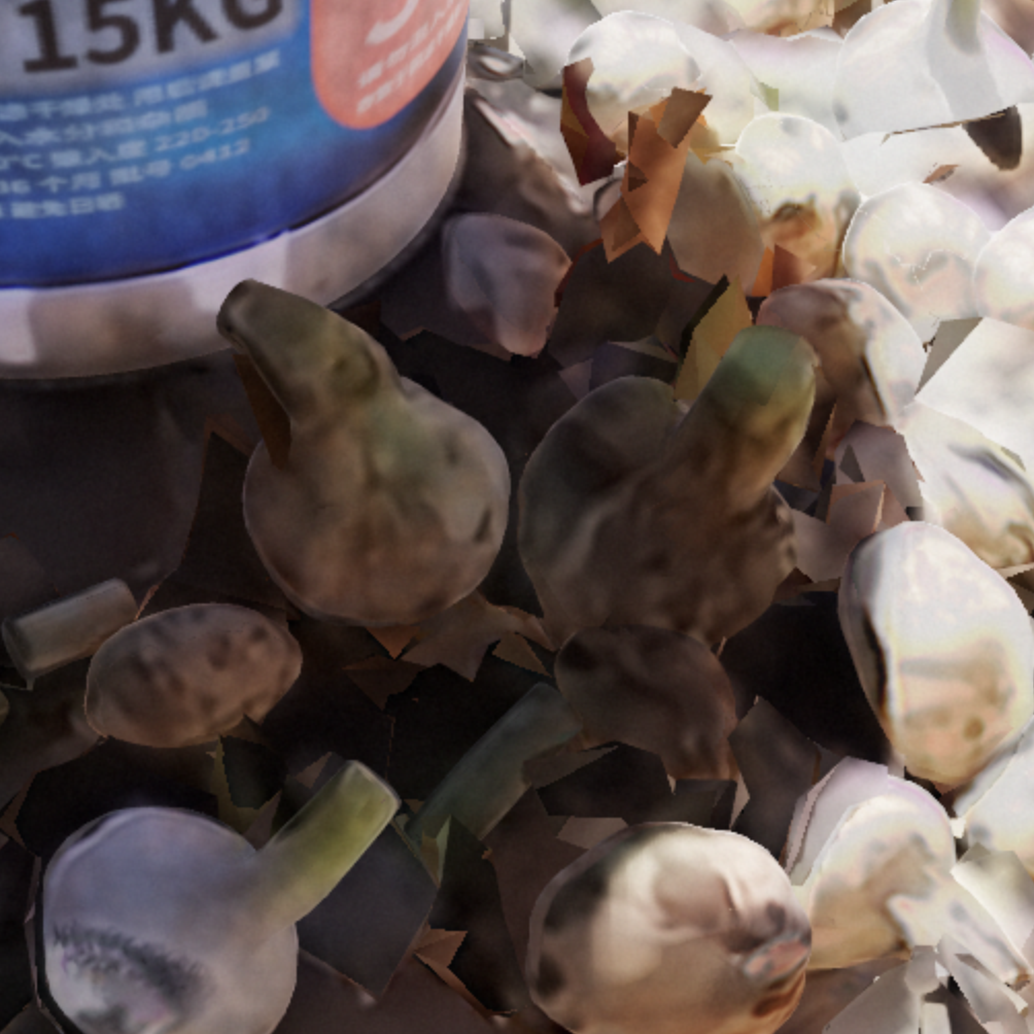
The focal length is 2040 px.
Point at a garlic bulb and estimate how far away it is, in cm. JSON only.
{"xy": [347, 520], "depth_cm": 47.9}
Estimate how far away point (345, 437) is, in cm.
47.1
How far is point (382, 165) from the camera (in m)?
0.56
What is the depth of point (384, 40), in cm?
53.4
